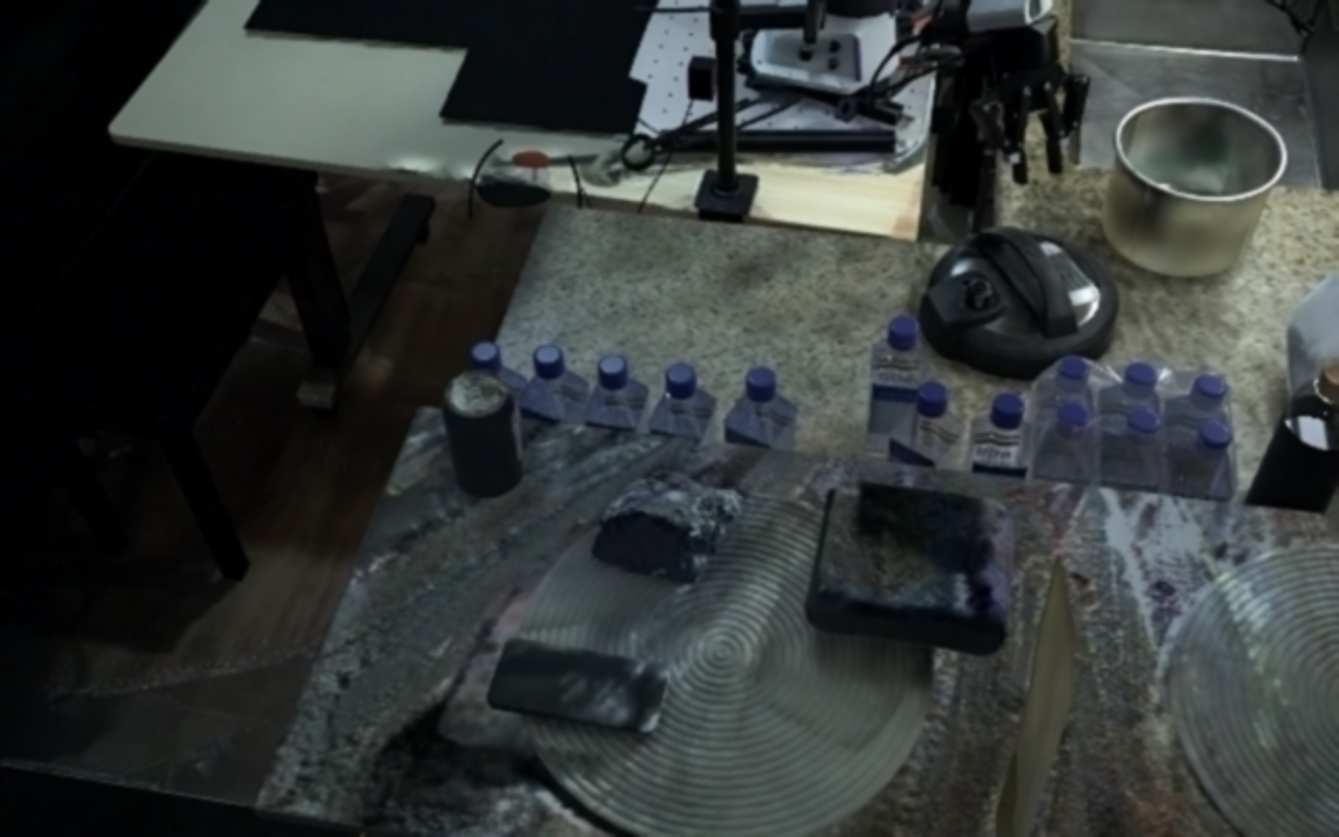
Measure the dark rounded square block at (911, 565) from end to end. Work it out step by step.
Physical size ≈ 17.3 cm
Opposite edges: (816, 552), (1012, 580)
Apparent size = √((1012 − 816)² + (580 − 552)²) = 198 px
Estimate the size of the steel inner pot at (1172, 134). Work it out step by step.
Physical size ≈ 22.7 cm
Opposite edges: (1181, 276), (1207, 98)
Apparent size = √((1207 − 1181)² + (276 − 98)²) = 180 px
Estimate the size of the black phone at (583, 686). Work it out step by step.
Physical size ≈ 14.9 cm
Opposite edges: (495, 671), (663, 701)
Apparent size = √((663 − 495)² + (701 − 671)²) = 171 px
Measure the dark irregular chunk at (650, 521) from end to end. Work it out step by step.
Physical size ≈ 11.2 cm
Opposite edges: (606, 508), (719, 543)
Apparent size = √((719 − 606)² + (543 − 508)²) = 118 px
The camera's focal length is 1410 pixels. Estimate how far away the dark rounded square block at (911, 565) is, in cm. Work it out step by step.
Distance = focal length × physical size ÷ apparent size = 1410 × 17.3 ÷ 198 = 123.2 cm
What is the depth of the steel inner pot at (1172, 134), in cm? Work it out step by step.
Distance = focal length × physical size ÷ apparent size = 1410 × 22.7 ÷ 180 = 177.8 cm
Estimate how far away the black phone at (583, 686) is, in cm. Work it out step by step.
Distance = focal length × physical size ÷ apparent size = 1410 × 14.9 ÷ 171 = 122.9 cm
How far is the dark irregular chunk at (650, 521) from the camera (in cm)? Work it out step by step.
Distance = focal length × physical size ÷ apparent size = 1410 × 11.2 ÷ 118 = 133.8 cm
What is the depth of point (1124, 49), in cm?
229.7
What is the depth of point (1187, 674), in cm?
121.1
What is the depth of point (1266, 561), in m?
1.29
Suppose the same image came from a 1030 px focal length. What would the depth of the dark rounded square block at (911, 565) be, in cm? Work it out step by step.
Distance = focal length × physical size ÷ apparent size = 1030 × 17.3 ÷ 198 = 90.0 cm
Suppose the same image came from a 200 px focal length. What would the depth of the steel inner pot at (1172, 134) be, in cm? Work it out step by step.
Distance = focal length × physical size ÷ apparent size = 200 × 22.7 ÷ 180 = 25.2 cm
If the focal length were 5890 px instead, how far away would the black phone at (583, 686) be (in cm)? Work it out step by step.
Distance = focal length × physical size ÷ apparent size = 5890 × 14.9 ÷ 171 = 513.2 cm
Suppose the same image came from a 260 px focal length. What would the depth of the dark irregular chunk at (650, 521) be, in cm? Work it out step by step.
Distance = focal length × physical size ÷ apparent size = 260 × 11.2 ÷ 118 = 24.7 cm
